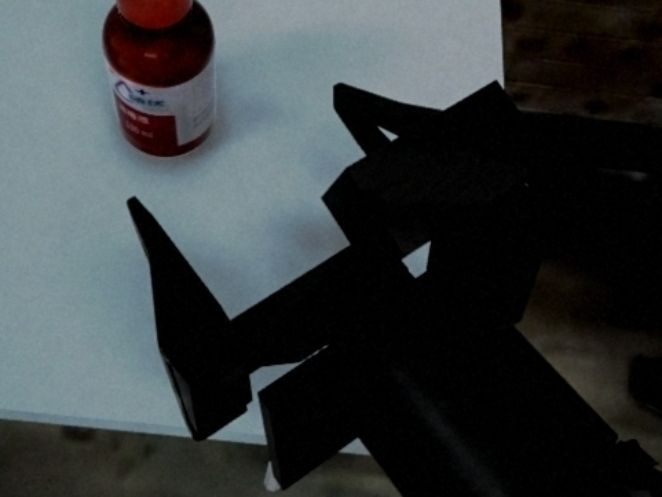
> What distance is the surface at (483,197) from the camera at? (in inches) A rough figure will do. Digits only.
7
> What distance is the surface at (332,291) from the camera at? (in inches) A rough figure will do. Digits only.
10
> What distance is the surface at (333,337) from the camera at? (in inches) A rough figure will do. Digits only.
9
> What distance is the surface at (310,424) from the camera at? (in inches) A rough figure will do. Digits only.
10
